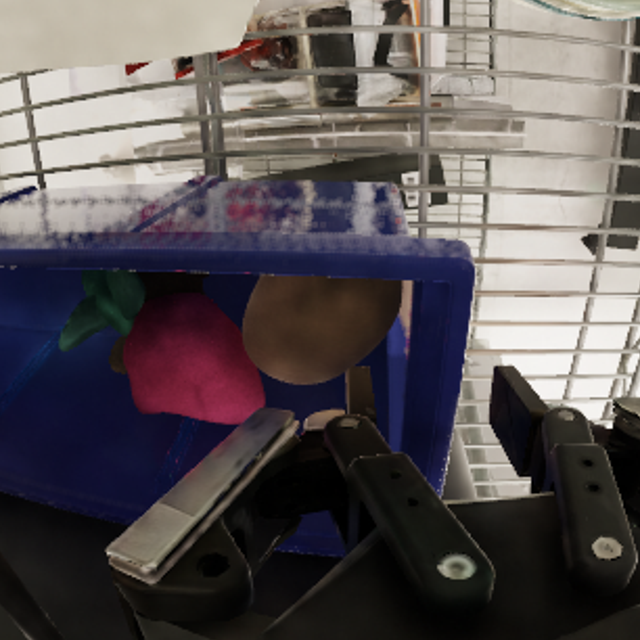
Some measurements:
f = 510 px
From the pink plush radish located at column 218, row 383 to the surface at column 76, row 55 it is 0.163 m.
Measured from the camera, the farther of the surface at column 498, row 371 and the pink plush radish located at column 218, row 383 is the pink plush radish located at column 218, row 383.
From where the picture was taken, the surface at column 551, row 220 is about 0.971 m away.
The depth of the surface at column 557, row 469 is 0.094 m.
